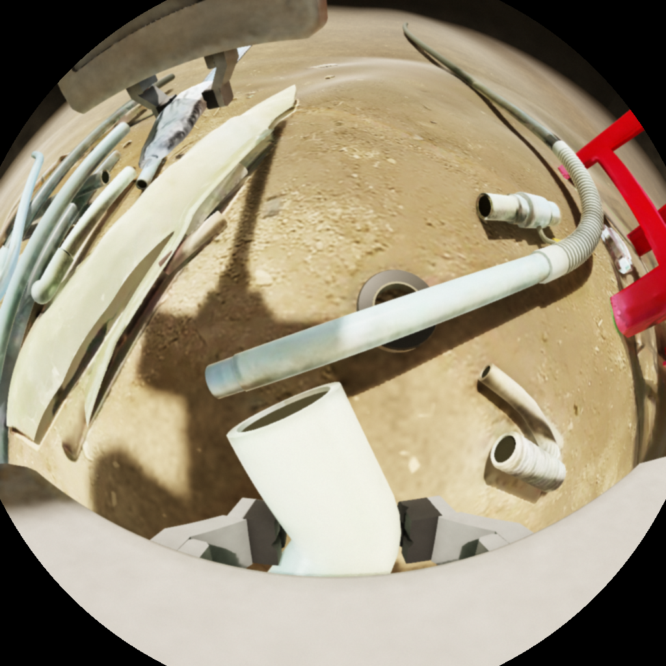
[request] Compare the depth of the pale elbow fitting at pixel [317, 453] and the pale valve fitting at pixel [534, 207]. Which is farther?
[reply] pale valve fitting
[request] Is the distance from the camera to point [590, 246] smaller than the distance from the camera to the pale pipe at pixel [88, 222]?
[reply] yes
[request] Less than 50 cm between the lens and the red plastic stool at pixel [618, 304]?
[reply] yes
